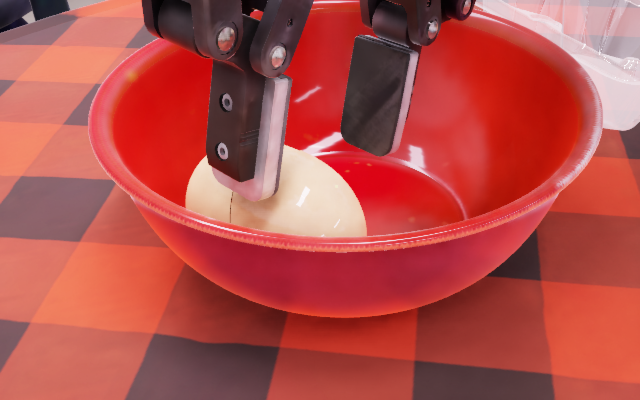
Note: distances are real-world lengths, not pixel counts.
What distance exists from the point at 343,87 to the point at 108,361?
0.500ft

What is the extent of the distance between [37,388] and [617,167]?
230 mm

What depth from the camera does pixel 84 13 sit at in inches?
17.80

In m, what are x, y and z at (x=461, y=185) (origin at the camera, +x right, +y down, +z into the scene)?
(0.054, -0.006, 0.298)

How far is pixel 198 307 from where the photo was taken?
0.252 meters

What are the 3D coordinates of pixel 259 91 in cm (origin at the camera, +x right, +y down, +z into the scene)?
(-1.6, -2.9, 20.4)

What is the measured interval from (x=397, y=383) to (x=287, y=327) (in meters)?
0.040

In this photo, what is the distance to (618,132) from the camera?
0.334 meters

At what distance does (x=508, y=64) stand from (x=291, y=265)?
0.137 metres

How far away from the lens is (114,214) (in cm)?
29.4

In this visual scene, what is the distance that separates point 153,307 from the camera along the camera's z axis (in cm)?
25.2

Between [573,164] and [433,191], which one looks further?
[433,191]

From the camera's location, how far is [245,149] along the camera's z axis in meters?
0.209

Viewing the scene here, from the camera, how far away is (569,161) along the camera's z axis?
0.216 metres

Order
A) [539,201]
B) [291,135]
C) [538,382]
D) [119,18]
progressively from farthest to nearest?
[119,18] > [291,135] > [538,382] > [539,201]

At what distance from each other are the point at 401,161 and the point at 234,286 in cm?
11.7

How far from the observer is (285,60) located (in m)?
0.200

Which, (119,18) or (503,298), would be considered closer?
(503,298)

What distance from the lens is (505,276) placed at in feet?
0.855

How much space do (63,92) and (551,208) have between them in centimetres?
23.3

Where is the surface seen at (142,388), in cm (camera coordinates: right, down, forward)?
(-5.2, 5.5, 22.5)

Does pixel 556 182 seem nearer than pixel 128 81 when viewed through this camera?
Yes

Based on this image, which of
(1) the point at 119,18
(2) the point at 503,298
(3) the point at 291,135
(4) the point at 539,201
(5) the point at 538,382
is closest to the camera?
(4) the point at 539,201
